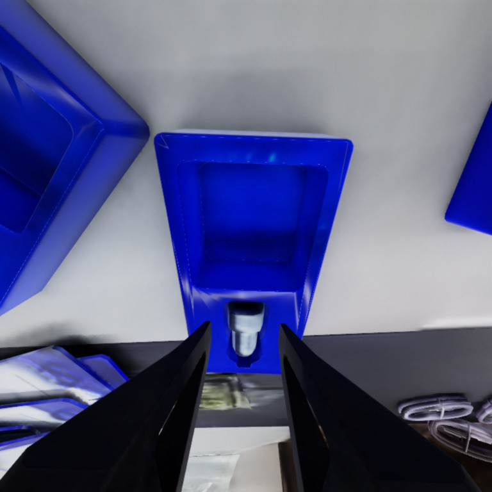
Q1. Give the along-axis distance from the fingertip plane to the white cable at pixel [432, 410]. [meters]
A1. 0.067

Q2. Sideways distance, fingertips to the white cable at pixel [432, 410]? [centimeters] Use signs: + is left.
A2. -22.3

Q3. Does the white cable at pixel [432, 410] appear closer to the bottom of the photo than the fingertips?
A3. yes

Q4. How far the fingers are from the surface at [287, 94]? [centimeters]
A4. 12.4

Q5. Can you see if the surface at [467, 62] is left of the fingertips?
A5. no

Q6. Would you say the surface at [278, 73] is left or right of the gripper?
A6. right

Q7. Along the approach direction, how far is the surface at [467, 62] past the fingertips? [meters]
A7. 0.018

